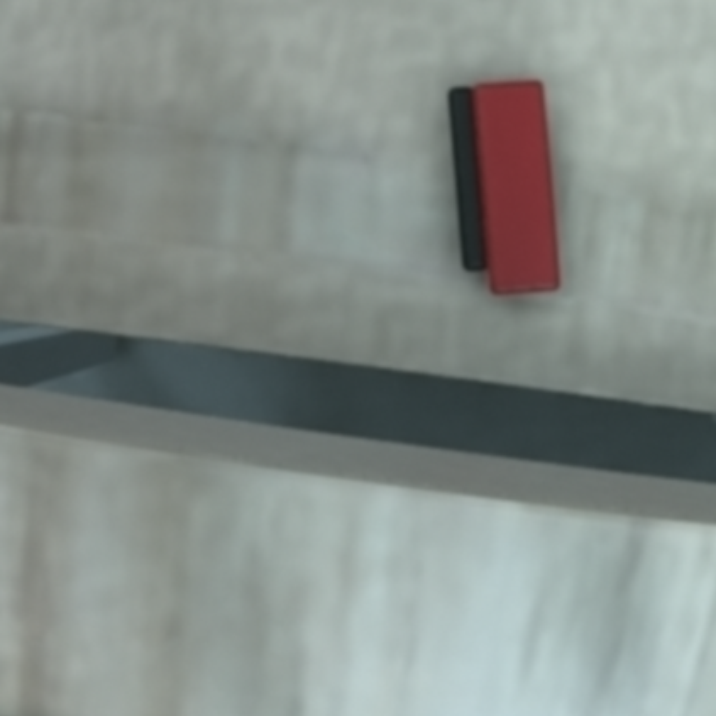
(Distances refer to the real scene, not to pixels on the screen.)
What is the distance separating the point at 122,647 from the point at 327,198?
0.077m

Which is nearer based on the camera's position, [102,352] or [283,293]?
[283,293]

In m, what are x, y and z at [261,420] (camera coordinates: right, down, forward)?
(-0.095, 0.061, 0.860)

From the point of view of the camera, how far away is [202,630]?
0.104 m

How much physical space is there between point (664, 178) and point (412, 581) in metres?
0.080

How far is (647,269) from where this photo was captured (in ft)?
0.456

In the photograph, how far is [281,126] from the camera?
0.142m

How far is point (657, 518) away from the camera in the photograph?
3.87 inches

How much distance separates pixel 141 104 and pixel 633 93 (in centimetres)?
8.3

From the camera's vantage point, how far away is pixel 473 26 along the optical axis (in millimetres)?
137

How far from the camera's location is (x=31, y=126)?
14.5 centimetres

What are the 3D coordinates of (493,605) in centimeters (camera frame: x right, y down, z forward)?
(1.6, 2.9, 10.1)

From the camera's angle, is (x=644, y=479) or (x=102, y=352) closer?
(x=644, y=479)

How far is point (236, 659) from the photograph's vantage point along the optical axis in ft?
0.341

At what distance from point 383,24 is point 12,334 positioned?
1.993 feet

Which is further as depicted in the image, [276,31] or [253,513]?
[276,31]

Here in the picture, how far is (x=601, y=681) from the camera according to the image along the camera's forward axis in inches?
3.95
